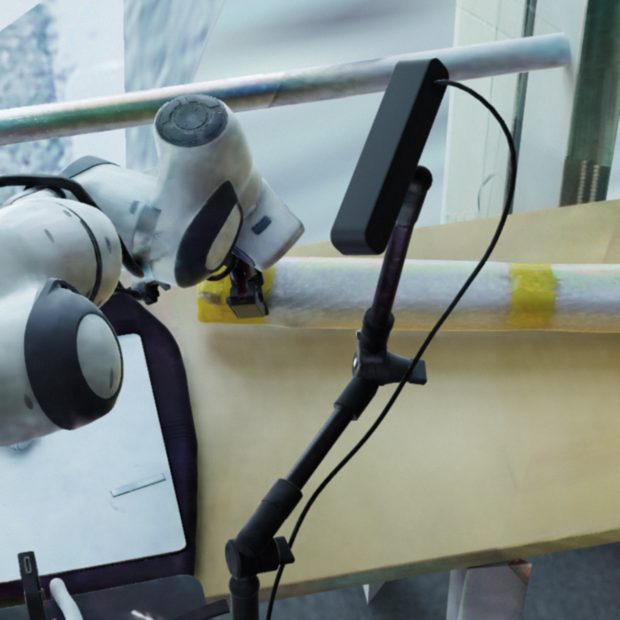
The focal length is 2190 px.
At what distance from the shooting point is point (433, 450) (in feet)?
7.666

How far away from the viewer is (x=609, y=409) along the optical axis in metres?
2.376

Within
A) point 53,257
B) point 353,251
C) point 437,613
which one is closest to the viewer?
point 353,251

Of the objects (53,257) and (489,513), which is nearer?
(53,257)

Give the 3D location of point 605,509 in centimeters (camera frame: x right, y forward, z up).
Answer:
(30.8, 228.7, -20.8)

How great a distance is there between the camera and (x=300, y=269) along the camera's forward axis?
2.391m

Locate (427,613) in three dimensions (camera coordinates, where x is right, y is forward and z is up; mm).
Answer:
(162, 3029, -420)

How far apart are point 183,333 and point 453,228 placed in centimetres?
34.9

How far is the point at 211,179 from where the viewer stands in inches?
82.42

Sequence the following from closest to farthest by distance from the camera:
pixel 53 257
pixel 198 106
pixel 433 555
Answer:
pixel 53 257
pixel 198 106
pixel 433 555

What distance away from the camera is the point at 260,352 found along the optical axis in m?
2.426

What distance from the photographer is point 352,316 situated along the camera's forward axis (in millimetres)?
2384

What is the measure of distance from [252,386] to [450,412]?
21.8 centimetres

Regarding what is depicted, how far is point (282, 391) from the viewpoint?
2390 mm

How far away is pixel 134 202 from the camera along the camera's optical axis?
2095 millimetres

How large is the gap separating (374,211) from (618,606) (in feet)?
4.905

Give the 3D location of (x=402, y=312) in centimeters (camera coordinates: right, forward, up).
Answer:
(10.0, 238.1, -0.2)

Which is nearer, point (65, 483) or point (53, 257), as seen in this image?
point (53, 257)

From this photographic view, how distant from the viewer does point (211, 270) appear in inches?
83.30

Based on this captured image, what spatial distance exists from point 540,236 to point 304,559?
530mm

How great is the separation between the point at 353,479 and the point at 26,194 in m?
0.518

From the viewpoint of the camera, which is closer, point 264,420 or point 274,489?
point 274,489

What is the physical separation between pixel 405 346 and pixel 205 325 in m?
0.225
